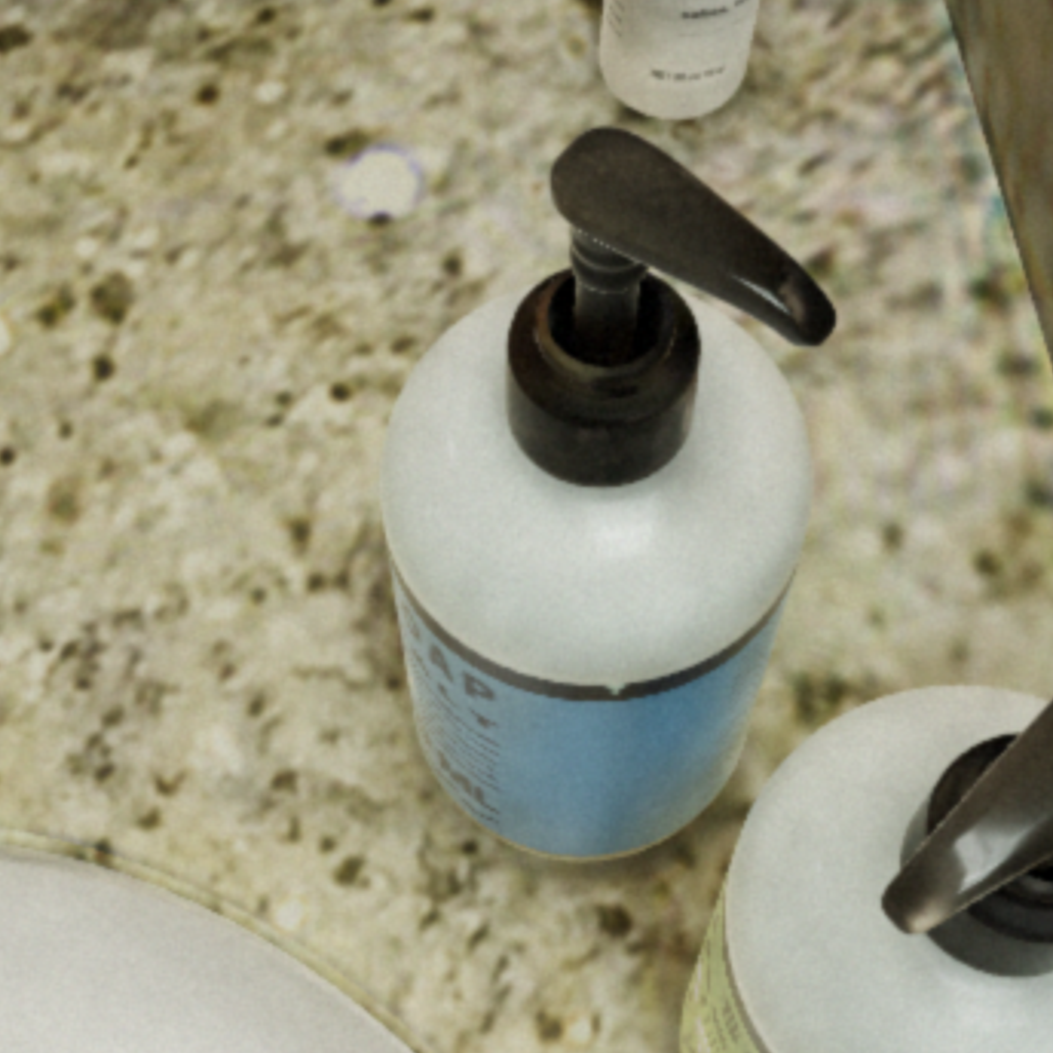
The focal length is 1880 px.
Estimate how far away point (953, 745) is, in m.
0.25
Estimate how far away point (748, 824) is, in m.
0.27
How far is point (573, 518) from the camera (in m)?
0.27
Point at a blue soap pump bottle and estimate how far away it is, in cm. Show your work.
Position in the image: (586, 613)
Endpoints: (391, 570), (795, 570)
Size in pixels = 795 - 391 = 404 px
True size ≈ 6.1 cm
Distance from the camera = focal length * true size / size in pixels = 1880 * 6.1 / 404 = 28.4 cm
